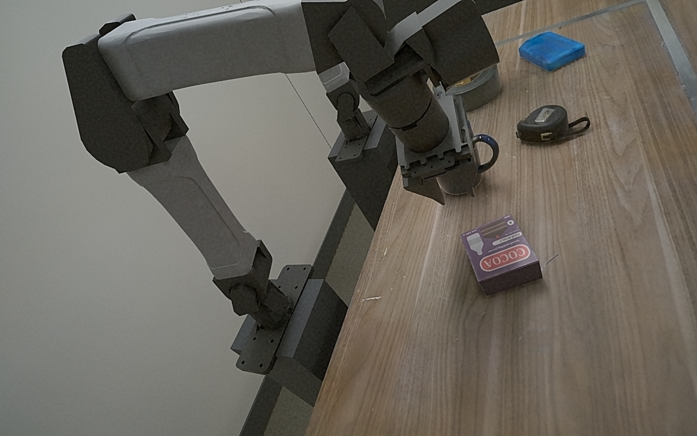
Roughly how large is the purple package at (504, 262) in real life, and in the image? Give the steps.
Actual span ≈ 9.4 cm
Edge pixels: (489, 222), (514, 287)
Span in the image = √((514 - 489)² + (287 - 222)²) = 70 px
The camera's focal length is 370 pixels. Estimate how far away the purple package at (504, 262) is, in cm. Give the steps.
Distance = focal length × actual span / span in the image = 370 × 9.4 / 70 = 49.7 cm
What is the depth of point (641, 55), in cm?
65.6
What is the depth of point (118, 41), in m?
0.315
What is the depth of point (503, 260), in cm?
46.7
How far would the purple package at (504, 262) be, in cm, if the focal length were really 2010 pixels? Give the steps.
Distance = focal length × actual span / span in the image = 2010 × 9.4 / 70 = 269.9 cm
